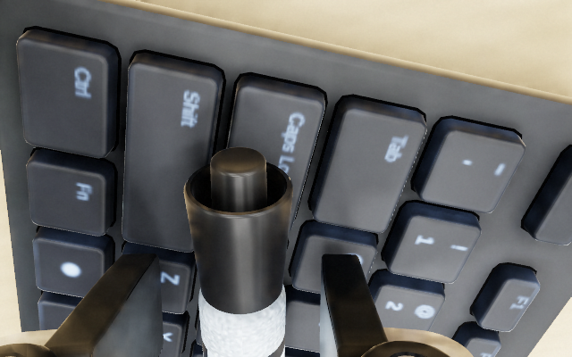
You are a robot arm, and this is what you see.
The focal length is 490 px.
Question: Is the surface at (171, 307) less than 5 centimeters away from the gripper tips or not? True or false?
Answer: true

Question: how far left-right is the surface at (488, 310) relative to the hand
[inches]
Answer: Roughly 2.1 inches to the right.

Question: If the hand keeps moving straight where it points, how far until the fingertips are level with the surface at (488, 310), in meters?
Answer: Estimated 0.006 meters.

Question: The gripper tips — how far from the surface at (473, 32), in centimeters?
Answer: Looks like 7.3 centimeters.

